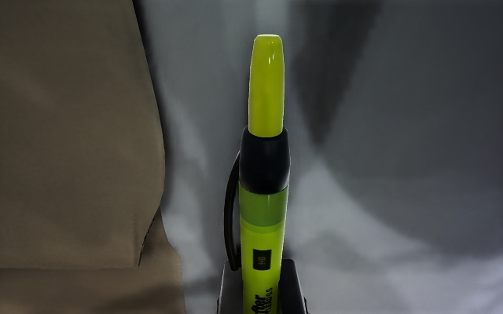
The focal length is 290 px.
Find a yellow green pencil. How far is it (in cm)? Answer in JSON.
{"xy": [258, 261], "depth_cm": 8.2}
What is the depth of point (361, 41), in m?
0.071
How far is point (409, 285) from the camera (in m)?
0.119
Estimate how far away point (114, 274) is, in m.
0.105
